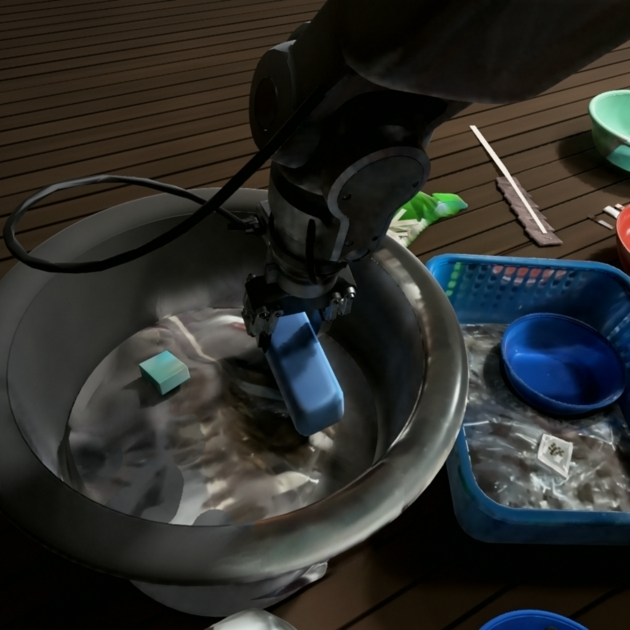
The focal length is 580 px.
Jaw opening for the pale turquoise box? -> Approximately 3.8 centimeters
Which is nearest the camera out of the blue glasses case and the grey-brown layered strip at (519, 200)? -> The blue glasses case
If you measured from the camera, would the blue bowl at (544, 350) or the pale turquoise box be closer? -> The pale turquoise box
What distance is there between the grey-brown layered strip at (519, 200) and the blue bowl at (544, 350)? -> Approximately 39.8 centimeters
